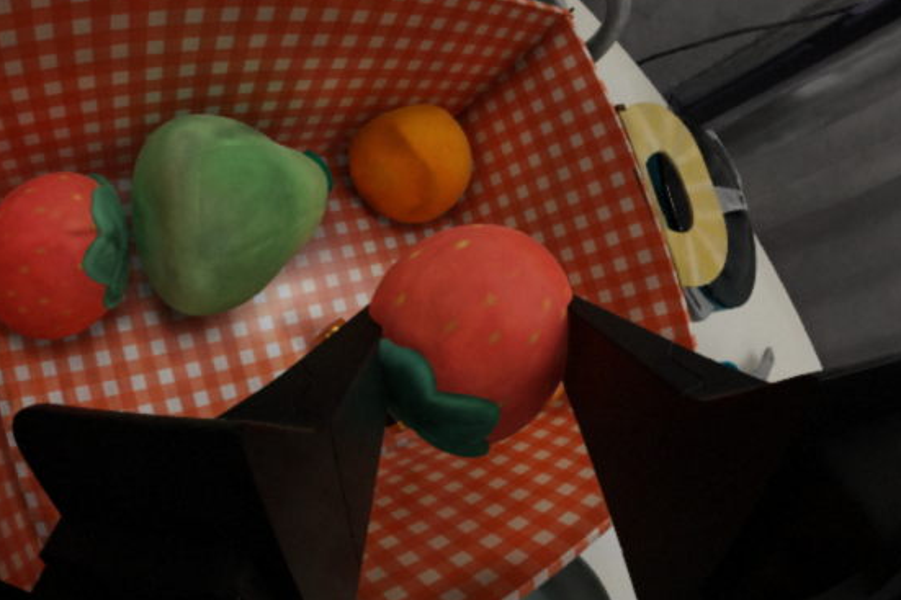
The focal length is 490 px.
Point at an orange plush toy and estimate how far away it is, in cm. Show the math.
Position in the image: (394, 165)
Endpoints: (358, 191), (465, 137)
Apparent size = sqrt((465 - 358)^2 + (191 - 137)^2) = 120 px
True size ≈ 5.2 cm
Distance = focal length * true size / apparent size = 490 * 5.2 / 120 = 21.2 cm
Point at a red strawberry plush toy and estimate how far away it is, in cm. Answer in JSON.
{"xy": [491, 322], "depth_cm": 8.6}
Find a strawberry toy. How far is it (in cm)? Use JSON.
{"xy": [66, 260], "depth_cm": 11.2}
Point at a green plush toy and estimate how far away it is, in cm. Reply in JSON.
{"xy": [242, 213], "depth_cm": 13.0}
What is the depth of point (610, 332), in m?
0.081
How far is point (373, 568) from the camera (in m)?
0.116
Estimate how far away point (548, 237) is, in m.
0.201
